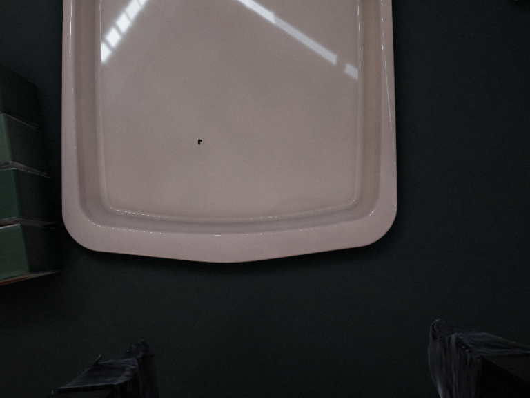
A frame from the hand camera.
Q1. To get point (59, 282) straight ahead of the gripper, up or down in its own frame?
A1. down

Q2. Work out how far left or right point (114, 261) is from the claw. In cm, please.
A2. 7.2 centimetres left

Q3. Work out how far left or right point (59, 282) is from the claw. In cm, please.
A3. 9.8 centimetres left

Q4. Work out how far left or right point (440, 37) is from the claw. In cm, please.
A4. 8.2 centimetres right

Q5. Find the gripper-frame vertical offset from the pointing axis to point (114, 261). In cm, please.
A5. 3.3 centimetres down

